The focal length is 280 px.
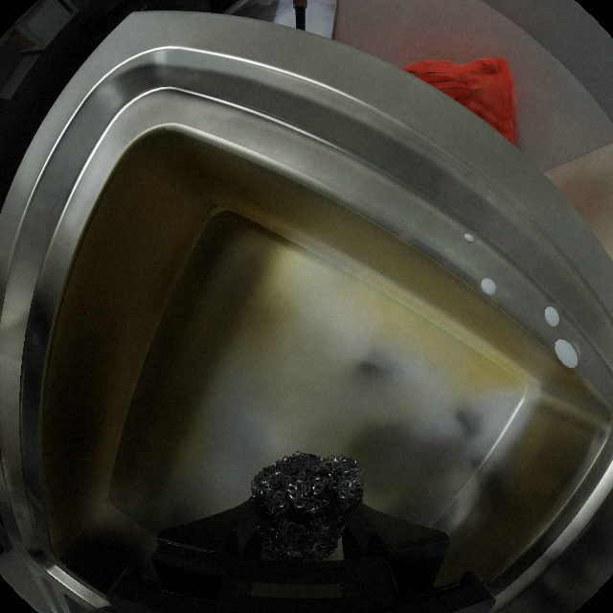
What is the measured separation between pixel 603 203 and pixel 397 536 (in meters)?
0.66

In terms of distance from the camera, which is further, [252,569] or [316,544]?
[316,544]

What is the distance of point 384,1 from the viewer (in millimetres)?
295

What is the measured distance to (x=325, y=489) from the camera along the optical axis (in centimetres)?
10.8

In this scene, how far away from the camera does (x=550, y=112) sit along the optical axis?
337 millimetres

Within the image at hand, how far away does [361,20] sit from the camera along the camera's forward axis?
369 mm

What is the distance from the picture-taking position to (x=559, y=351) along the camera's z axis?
0.12 metres

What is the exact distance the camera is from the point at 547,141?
41.8 cm

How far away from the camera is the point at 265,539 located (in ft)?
0.36

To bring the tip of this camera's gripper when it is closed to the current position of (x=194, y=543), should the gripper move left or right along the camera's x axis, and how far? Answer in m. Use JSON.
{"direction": "left", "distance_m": 0.032}

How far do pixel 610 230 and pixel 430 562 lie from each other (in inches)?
23.24

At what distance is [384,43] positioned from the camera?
0.41 meters

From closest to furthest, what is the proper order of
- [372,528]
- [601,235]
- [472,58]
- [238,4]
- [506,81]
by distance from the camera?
[372,528], [506,81], [601,235], [472,58], [238,4]

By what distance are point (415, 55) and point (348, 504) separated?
0.75 meters

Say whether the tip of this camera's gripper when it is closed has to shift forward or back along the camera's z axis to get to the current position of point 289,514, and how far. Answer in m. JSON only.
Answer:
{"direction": "back", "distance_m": 0.027}

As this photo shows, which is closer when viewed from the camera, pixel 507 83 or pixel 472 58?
pixel 507 83

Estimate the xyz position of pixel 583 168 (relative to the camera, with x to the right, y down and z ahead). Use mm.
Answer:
(640, -320, 361)

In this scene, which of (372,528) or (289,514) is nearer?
(372,528)

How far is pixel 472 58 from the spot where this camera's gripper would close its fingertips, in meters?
0.74

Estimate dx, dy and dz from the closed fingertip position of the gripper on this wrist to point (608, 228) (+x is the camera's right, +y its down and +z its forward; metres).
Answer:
(0.547, -0.249, 0.150)

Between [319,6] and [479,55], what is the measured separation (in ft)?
4.20

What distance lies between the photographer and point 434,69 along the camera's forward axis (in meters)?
0.34

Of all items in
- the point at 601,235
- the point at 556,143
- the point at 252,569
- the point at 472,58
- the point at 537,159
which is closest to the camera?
the point at 252,569

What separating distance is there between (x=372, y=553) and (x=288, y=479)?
4.9cm

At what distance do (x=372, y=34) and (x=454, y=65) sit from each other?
0.22 meters

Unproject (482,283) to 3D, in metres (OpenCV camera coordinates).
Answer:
(0.082, -0.011, 0.113)

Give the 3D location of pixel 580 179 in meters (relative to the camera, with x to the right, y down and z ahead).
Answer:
(0.622, -0.288, 0.369)
